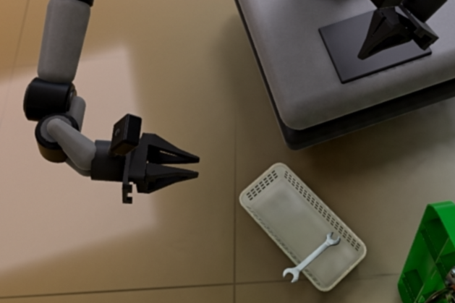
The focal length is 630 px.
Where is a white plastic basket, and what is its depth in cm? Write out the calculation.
Pixel: (283, 206)
Endpoints: (256, 179), (347, 273)
Span in the image = sqrt((347 - 256)^2 + (273 - 179)^2) = 131 px
True span: about 27.4 cm
Depth = focal length * true span / span in the image = 630 * 27.4 / 131 = 131.8 cm
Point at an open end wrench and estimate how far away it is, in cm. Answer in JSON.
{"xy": [310, 258], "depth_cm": 127.0}
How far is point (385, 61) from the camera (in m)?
1.296
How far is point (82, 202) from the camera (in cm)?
144.4
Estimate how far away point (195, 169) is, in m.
1.452
